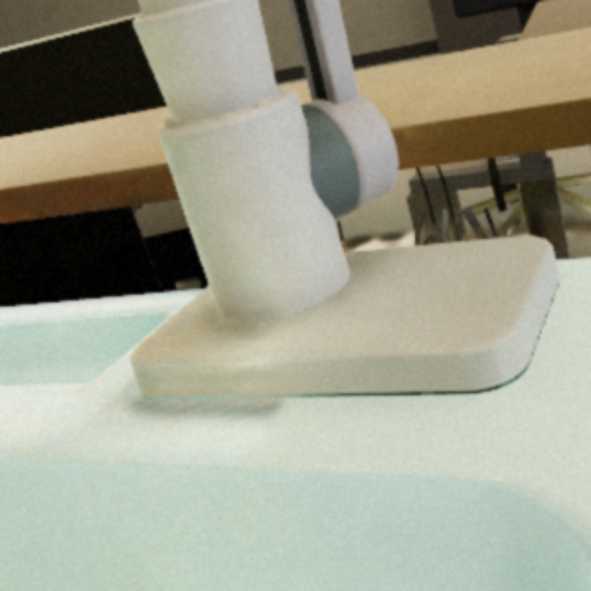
Operator: Guess how far pixel (291, 246) is from the lens. Reply in plain English.
Robot: Estimated at 16.3 cm.
Operator: How far from the camera would you say pixel (305, 580) is? Reply in plain English.
Robot: 14.2 cm from the camera.
Operator: How far is pixel (279, 578) to pixel (291, 246)? Reply in plain English.
Robot: The distance is about 6.0 cm.
Operator: How far does pixel (431, 481) lie from the point of view of this shot? Reply in plain English.
Robot: Roughly 12.1 cm.
